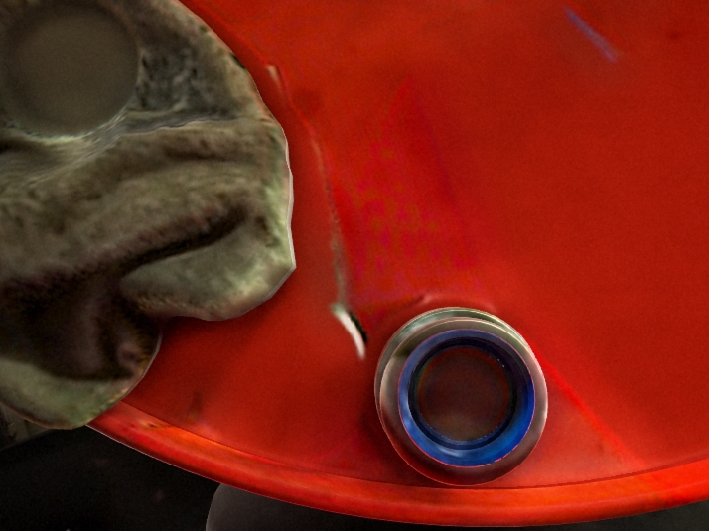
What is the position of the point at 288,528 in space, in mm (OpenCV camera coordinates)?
(-50, 200, 425)

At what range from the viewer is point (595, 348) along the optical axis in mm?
201

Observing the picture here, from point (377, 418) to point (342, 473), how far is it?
0.074 ft

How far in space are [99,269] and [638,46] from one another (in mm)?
206

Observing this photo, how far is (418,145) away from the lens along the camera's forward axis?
0.21 m

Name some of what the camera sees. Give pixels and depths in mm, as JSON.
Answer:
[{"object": "blue bottle cap", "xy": [458, 378], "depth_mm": 173}]

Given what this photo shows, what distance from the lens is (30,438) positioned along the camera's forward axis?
1.05 metres

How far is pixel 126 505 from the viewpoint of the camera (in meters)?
1.04

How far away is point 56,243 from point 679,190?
0.21 metres

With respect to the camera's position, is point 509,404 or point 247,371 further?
point 247,371

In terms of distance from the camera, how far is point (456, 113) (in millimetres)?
207

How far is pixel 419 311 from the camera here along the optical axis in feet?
0.67

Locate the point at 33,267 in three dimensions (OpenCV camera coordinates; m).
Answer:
(-0.098, 0.001, 0.173)

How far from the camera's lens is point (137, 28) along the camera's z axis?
0.20 m

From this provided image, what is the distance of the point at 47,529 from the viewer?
103.6 centimetres

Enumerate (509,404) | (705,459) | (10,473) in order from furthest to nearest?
(10,473) > (705,459) > (509,404)

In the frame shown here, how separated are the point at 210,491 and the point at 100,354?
37.32 inches
